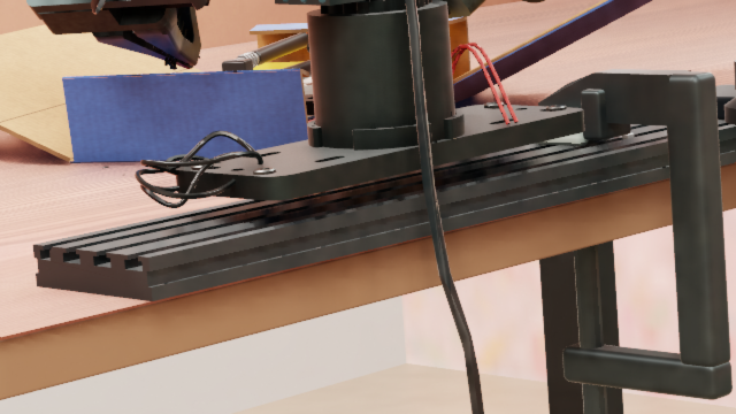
[request] What's the z-distance of point (230, 144) from the camera?
[reply] Estimated at 1.47 m.
[request] how far behind point (696, 315), depth-wise, is point (637, 53)?
[reply] Something like 0.62 m.
[request] What distance separates point (529, 94) from point (230, 144)?
[reply] It's about 0.28 m.
